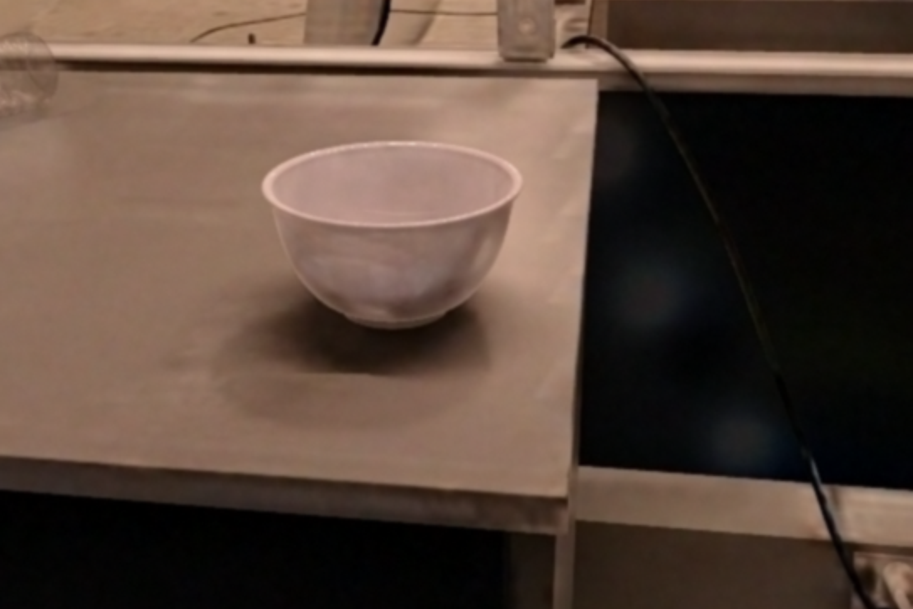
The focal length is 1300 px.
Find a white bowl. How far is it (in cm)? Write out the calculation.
Pixel: (380, 231)
Edge pixels: (279, 235), (504, 235)
Apparent size = 504 - 279 = 225 px
Actual size ≈ 10.7 cm
Depth = focal length * actual size / apparent size = 1300 * 10.7 / 225 = 61.8 cm
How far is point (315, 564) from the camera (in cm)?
88.6
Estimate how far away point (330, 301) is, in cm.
62.8
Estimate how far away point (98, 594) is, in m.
0.861
